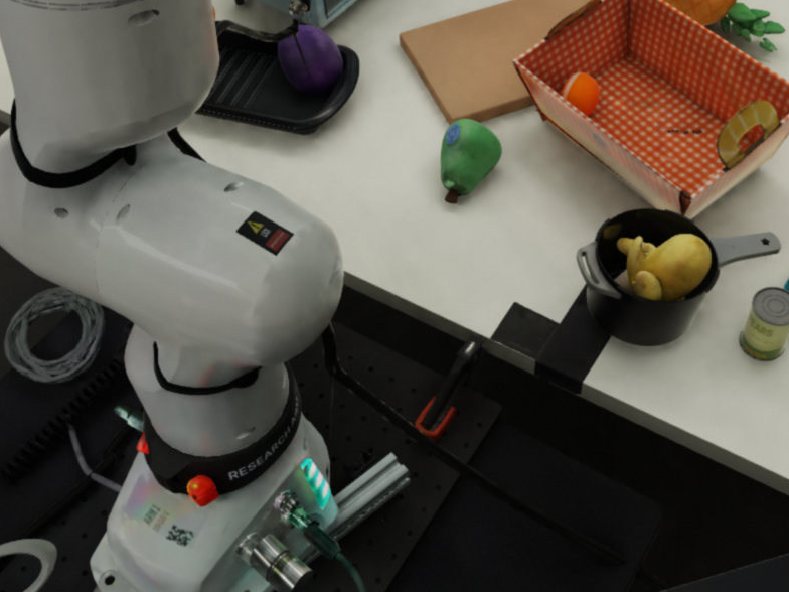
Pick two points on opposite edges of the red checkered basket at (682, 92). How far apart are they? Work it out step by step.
Actual size ≈ 27.1 cm
Opposite edges: (557, 24), (756, 169)
Apparent size = √((756 - 557)² + (169 - 24)²) = 246 px
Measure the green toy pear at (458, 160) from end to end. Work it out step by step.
Actual size ≈ 7.5 cm
Opposite edges: (441, 180), (487, 129)
Apparent size = √((487 - 441)² + (180 - 129)²) = 69 px
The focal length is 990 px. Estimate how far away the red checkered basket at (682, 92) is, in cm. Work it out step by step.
Depth = focal length · actual size / apparent size = 990 · 27.1 / 246 = 109.1 cm
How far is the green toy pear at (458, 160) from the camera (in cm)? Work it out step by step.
Depth = focal length · actual size / apparent size = 990 · 7.5 / 69 = 107.6 cm
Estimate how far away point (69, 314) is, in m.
1.079
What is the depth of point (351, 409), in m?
0.974
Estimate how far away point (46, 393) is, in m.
1.016
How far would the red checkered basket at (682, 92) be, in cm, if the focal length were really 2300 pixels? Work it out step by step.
Depth = focal length · actual size / apparent size = 2300 · 27.1 / 246 = 253.4 cm
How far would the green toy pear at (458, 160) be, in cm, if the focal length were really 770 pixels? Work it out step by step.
Depth = focal length · actual size / apparent size = 770 · 7.5 / 69 = 83.7 cm
